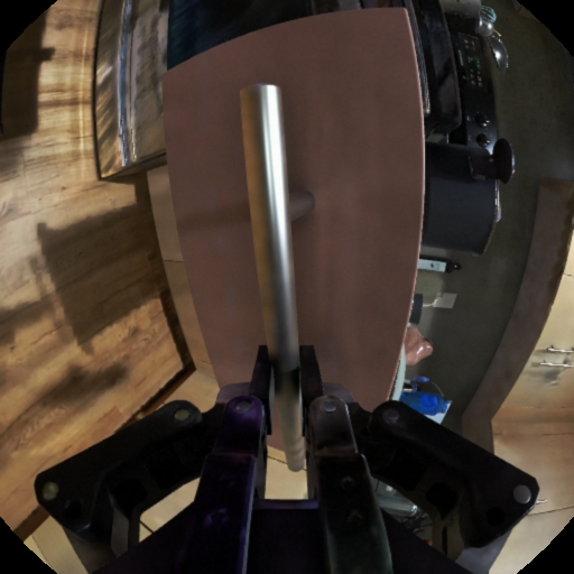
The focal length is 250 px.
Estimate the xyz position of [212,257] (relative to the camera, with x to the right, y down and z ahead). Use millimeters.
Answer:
(-40, -16, 132)

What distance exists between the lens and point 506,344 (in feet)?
2.801

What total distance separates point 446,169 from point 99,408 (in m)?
1.185

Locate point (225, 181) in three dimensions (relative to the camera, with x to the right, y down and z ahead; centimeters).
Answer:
(-2.8, -4.9, 10.8)

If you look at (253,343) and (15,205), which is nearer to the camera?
(253,343)

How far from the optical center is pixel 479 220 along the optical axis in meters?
0.329

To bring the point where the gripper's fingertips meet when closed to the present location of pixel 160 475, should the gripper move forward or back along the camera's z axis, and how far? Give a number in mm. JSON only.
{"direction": "back", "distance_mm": 56}

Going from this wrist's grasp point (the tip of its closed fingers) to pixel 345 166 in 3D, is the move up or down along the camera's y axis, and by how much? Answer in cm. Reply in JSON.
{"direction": "up", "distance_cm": 8.1}

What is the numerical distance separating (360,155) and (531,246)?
1.174m

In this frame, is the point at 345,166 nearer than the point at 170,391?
Yes

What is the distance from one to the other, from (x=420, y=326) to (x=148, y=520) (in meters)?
1.310

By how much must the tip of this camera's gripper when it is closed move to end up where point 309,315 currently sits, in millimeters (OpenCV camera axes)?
(11, -22, 5)

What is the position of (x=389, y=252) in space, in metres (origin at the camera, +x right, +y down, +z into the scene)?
(0.040, -0.013, 0.092)

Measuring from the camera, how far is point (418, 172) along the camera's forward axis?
75mm

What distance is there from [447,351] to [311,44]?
135.6 centimetres

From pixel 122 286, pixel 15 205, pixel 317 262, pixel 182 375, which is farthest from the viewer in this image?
pixel 182 375

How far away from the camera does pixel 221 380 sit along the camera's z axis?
0.183m

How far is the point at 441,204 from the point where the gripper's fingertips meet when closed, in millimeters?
386

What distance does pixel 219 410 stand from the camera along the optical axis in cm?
7.4

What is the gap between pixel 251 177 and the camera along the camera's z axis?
66 mm

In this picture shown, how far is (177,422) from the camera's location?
0.201 feet

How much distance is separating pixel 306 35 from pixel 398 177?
0.228ft

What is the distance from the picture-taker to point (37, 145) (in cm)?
37.2

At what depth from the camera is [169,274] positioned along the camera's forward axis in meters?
0.781

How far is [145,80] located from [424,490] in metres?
0.727

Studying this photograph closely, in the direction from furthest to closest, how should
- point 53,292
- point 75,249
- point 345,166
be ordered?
point 75,249 → point 53,292 → point 345,166
